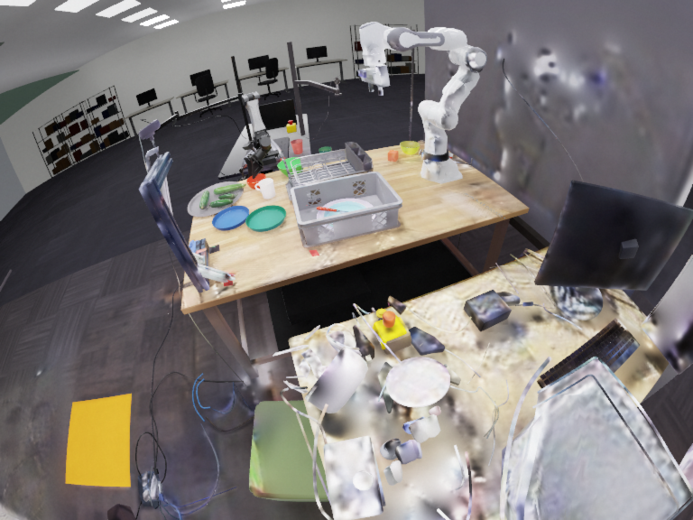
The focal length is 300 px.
Q1. Range to the gray dish rack located at [311, 177]? [feet]
A1. about 4.9 feet

Q2. hey which is further back, the green plate located at [261, 219] or the gray bin located at [383, 210]
A2. the green plate

Q3. How far does the cutlery caddy located at [364, 158] lie from the point of view of this shot? [feet]
A3. about 4.5 feet

Q4. How much distance lies between the gray dish rack located at [311, 177] and the blue plate located at [226, 218], point to point? [feet]
A4. about 1.6 feet

Q5. please estimate depth for the blue plate located at [226, 218]
[feet]
A5. about 4.4 feet

Q6. How much deeper does the spot at [289, 103] sit in the image than the spot at [261, 151]? [feet]
A6. about 2.1 feet

Q7. How far is the spot at [277, 113] from me, looking through this camera? [feet]
A7. about 7.2 feet

